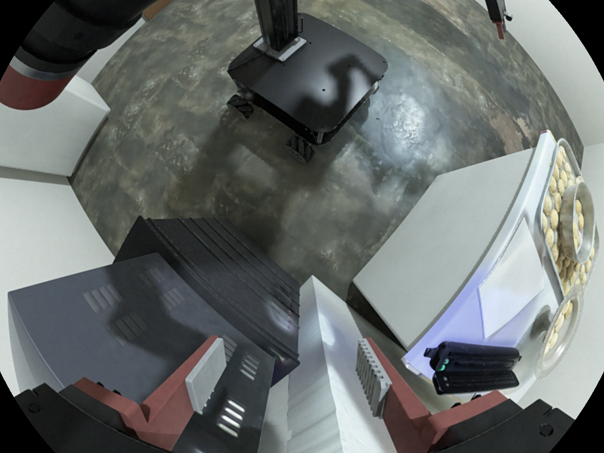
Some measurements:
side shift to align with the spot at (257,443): left: 5.6 centimeters
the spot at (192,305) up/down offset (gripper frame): down: 8.6 centimeters
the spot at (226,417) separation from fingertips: 25.1 centimeters
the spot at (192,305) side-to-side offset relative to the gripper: left: 21.1 centimeters
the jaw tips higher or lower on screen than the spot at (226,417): higher
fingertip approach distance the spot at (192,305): 30.1 centimeters
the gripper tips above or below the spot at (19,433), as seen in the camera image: above
